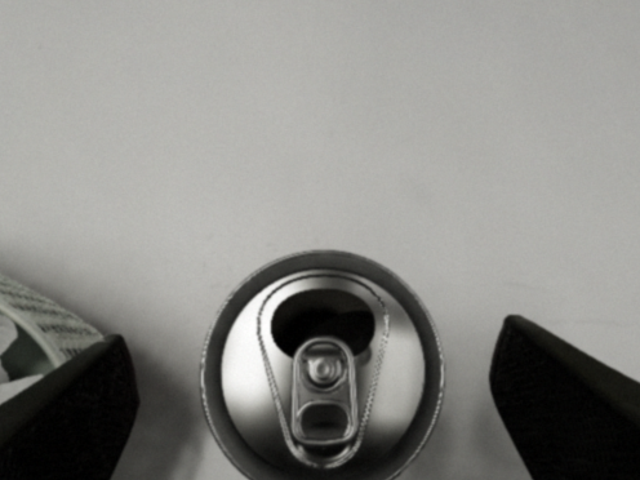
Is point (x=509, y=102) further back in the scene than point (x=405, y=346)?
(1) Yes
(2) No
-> 1
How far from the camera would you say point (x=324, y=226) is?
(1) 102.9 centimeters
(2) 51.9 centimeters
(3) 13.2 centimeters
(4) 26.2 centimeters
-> 4
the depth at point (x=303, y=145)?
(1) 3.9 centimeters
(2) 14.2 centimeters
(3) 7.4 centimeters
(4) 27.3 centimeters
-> 4
